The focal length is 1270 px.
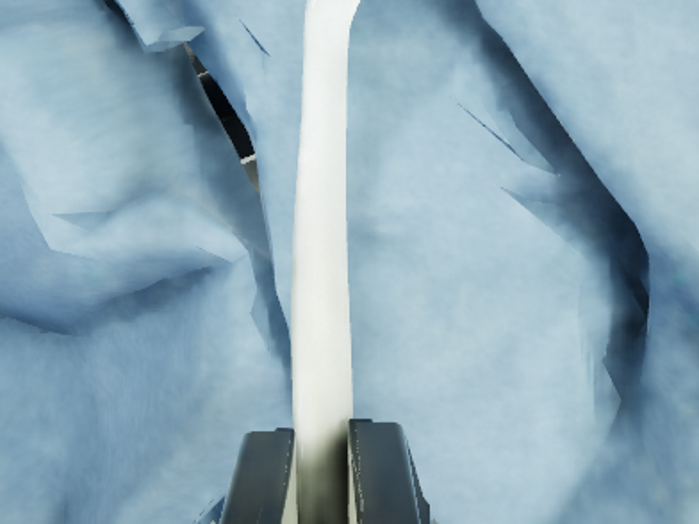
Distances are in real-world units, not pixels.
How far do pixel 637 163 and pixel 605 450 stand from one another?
47 mm

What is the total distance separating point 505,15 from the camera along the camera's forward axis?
0.686 ft

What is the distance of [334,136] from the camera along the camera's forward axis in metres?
0.18

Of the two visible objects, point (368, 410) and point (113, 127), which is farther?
point (113, 127)

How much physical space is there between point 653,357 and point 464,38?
2.52 inches

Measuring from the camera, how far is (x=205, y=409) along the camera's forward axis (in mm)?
214

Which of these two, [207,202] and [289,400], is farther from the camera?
[207,202]

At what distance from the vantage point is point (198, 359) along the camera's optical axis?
0.716 ft

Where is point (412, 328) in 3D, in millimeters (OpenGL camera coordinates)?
(10, -11, -209)

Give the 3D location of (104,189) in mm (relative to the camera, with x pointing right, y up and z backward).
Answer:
(-44, 13, -226)

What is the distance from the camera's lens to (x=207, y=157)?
0.26 m

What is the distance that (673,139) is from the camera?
0.645 feet

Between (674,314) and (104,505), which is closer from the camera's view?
(674,314)

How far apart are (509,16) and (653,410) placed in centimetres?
6.8

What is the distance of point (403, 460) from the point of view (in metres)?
0.15

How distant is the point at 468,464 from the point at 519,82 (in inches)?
2.58

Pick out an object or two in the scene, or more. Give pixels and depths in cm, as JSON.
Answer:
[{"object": "plastic spoon", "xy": [323, 312], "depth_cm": 16.7}]

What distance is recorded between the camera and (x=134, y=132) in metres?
0.23
